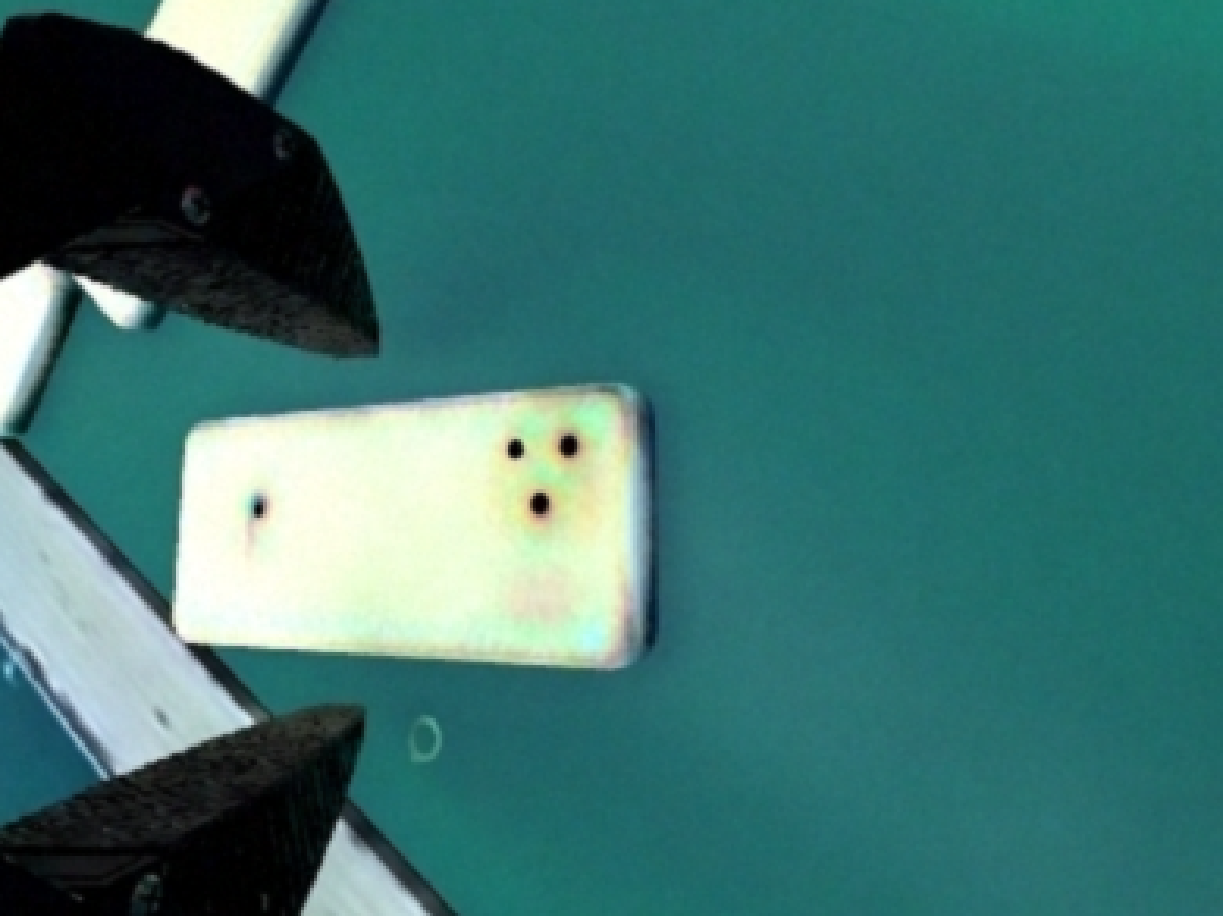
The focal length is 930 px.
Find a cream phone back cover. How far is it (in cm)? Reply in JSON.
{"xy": [500, 566], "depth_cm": 17.1}
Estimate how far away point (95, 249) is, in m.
0.124
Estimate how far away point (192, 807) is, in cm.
12.5
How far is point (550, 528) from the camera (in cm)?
16.7
